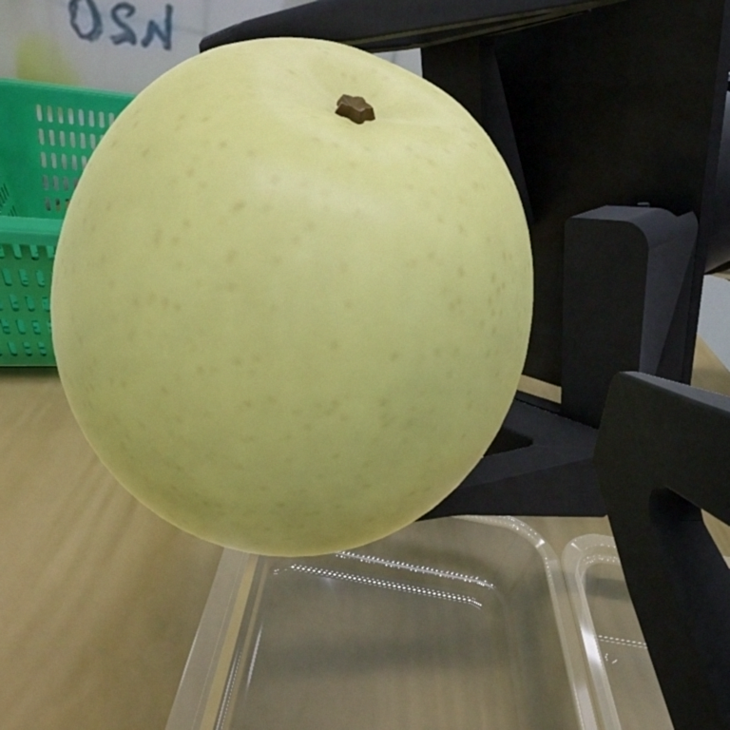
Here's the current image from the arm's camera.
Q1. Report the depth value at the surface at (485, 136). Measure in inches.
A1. 3.1

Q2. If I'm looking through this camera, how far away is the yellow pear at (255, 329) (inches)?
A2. 2.4

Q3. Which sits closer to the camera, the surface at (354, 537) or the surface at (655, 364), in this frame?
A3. surface at (354, 537)

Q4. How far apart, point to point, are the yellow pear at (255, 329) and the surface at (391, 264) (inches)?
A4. 0.6

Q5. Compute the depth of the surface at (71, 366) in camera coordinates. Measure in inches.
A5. 2.9

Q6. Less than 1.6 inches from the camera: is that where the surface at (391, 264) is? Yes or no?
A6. No

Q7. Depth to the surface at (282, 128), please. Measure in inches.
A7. 2.4

